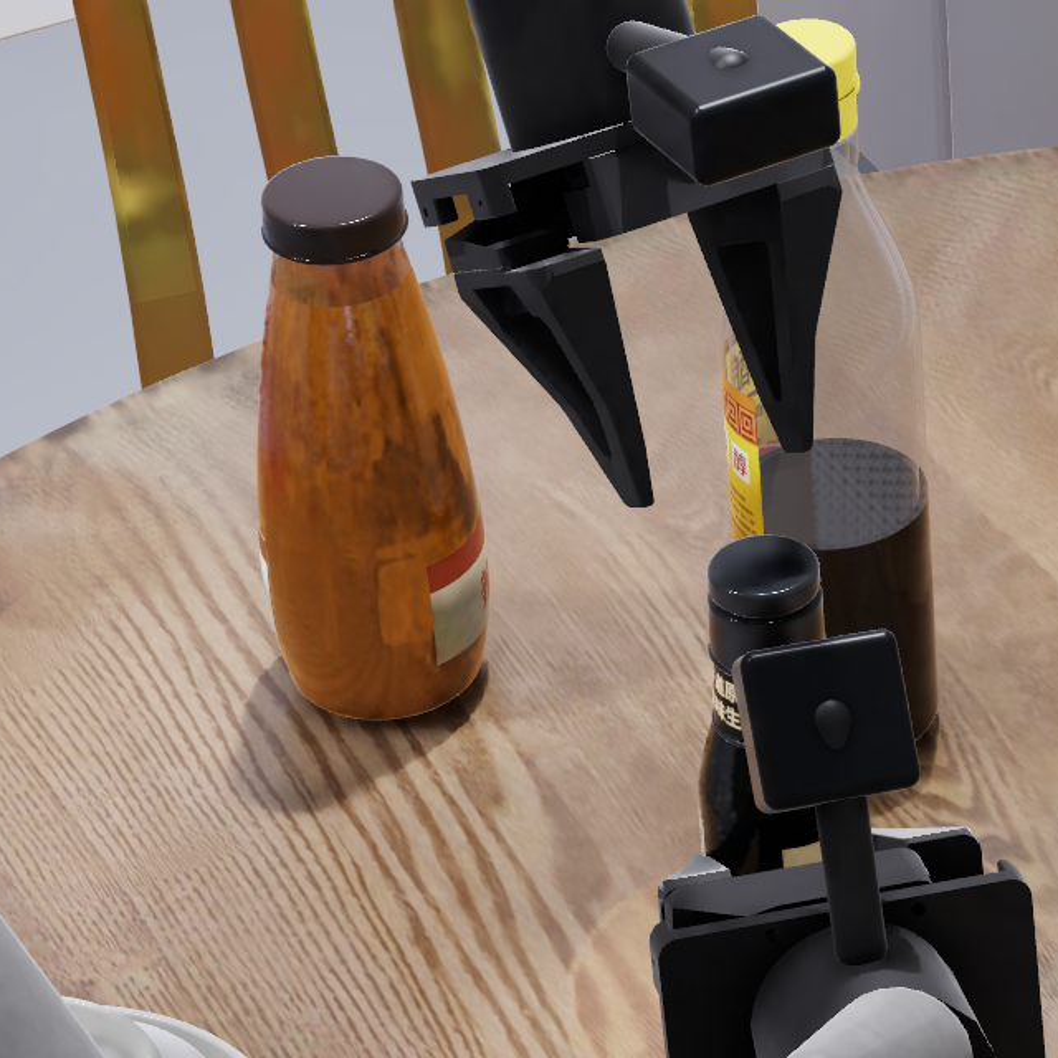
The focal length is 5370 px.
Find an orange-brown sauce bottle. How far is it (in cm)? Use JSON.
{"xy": [334, 374], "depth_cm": 172.3}
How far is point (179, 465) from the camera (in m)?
1.936
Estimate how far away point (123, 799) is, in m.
1.771
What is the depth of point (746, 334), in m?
1.480
